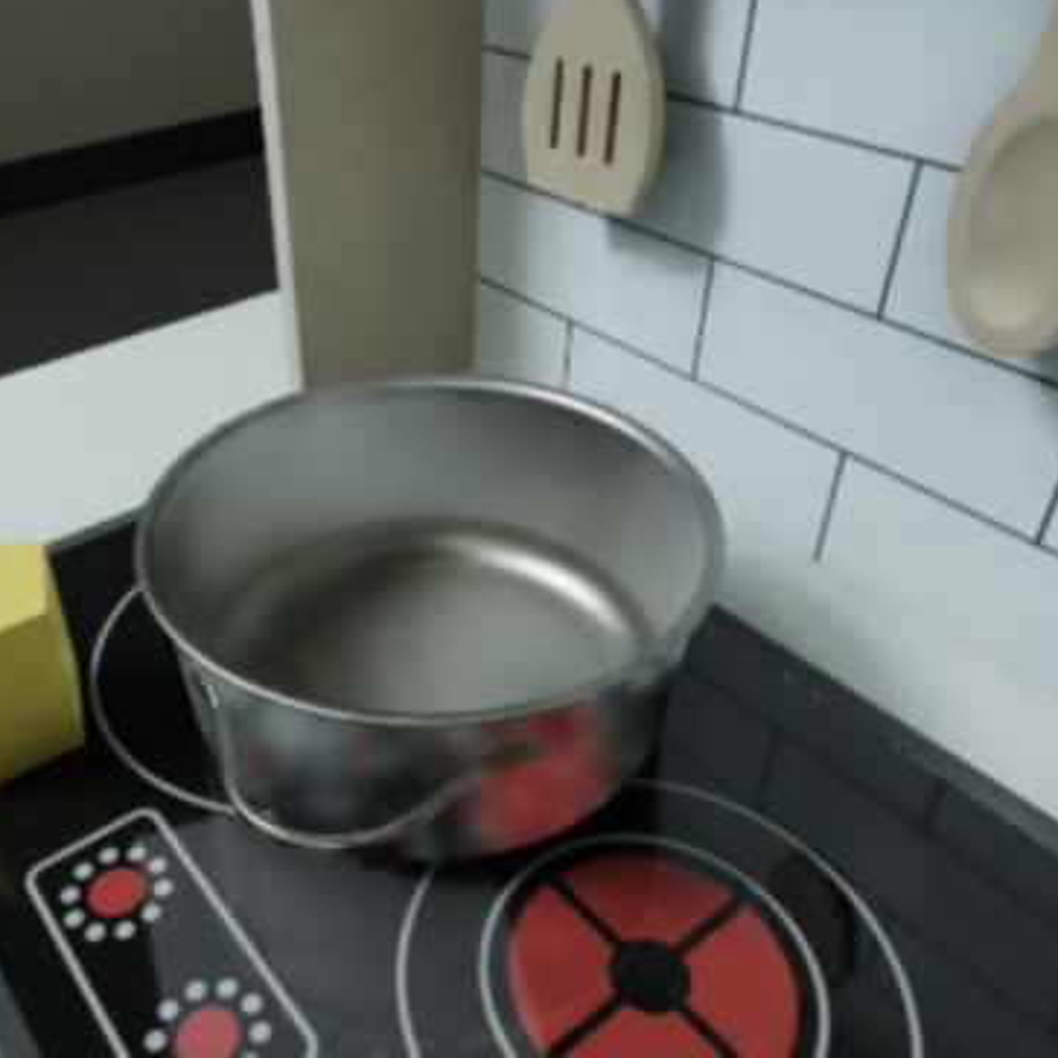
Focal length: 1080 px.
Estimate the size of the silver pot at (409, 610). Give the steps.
True span ≈ 10.1 cm
Edge pixels: (154, 616), (701, 616)
Span in pixels = 701 - 154 = 547 px
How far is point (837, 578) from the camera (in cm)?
28.9
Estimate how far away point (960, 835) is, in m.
0.22
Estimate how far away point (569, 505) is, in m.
0.27
